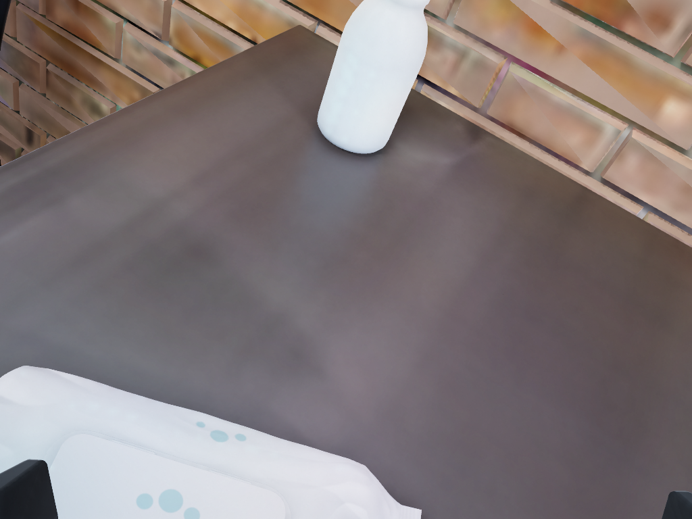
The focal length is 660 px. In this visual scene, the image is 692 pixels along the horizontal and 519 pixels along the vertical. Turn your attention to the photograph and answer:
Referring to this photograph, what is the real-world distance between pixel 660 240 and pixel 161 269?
43.3 cm

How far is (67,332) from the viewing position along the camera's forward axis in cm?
34.0

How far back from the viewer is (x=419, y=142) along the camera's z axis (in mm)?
574

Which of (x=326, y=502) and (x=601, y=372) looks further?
(x=601, y=372)

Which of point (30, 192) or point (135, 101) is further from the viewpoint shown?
point (135, 101)

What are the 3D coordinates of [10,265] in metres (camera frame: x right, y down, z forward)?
(-0.182, 0.003, 0.357)

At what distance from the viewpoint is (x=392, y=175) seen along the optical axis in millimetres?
527

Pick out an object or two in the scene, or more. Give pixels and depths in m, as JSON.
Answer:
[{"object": "white vase", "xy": [366, 44], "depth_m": 0.468}]

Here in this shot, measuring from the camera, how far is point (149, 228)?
1.336 ft

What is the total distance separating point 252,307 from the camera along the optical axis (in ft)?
1.274

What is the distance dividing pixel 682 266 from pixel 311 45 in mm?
393

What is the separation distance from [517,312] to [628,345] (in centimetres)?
8.6

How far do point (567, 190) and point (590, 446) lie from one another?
271 mm

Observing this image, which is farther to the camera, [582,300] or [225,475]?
[582,300]

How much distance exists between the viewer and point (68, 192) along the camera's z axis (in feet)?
1.338

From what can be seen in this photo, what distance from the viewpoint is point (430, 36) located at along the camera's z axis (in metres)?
0.618

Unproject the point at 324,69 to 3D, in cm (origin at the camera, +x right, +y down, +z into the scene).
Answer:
(-2.0, -17.7, 61.3)

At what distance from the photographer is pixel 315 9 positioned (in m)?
0.662
